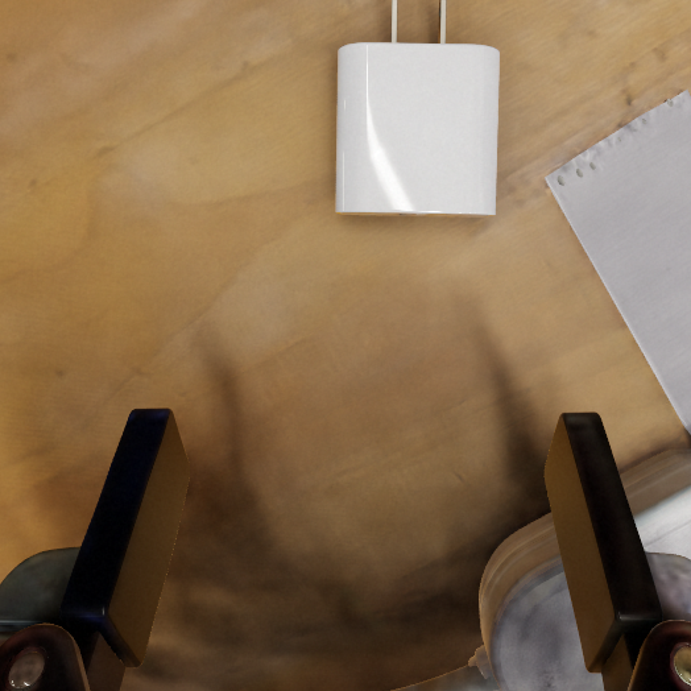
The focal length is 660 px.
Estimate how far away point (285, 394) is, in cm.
19.4
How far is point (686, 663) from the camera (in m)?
0.09
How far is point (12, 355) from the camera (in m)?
0.19
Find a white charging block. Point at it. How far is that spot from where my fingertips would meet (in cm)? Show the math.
Where the fingertips would meet: at (365, 402), depth ≈ 13.5 cm
White charging block: at (434, 140), depth ≈ 16.3 cm
Ahead = object depth - fingertip depth = 16.3 - 13.5 = 2.8 cm
Right of the fingertips ≈ 1.6 cm
Down from the fingertips ≈ -5.9 cm
Straight-line distance = √(ahead² + right² + down²) = √(2.8² + 1.6² + (-5.9)²) = 6.7 cm
